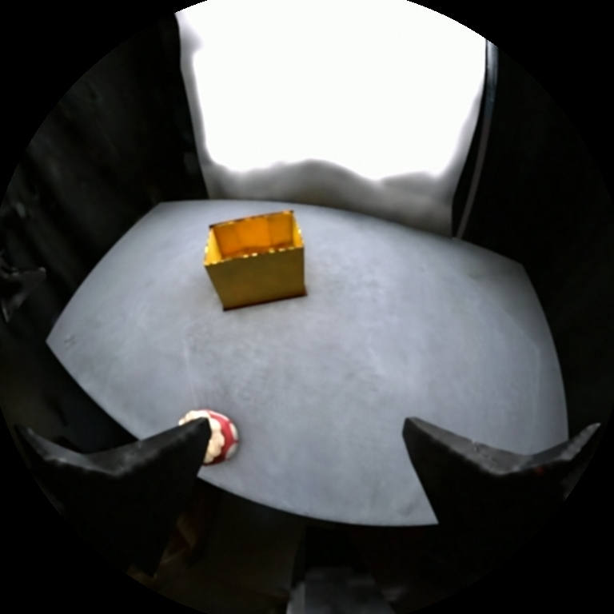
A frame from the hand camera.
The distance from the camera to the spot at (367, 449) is 218 millimetres.
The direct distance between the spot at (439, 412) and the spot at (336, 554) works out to 475 millimetres.
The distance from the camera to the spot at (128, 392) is 245 millimetres.
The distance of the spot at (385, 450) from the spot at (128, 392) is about 371 millimetres.
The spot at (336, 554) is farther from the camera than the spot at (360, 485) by 101 millimetres.
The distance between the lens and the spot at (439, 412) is 238 millimetres.
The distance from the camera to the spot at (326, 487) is 192 millimetres.
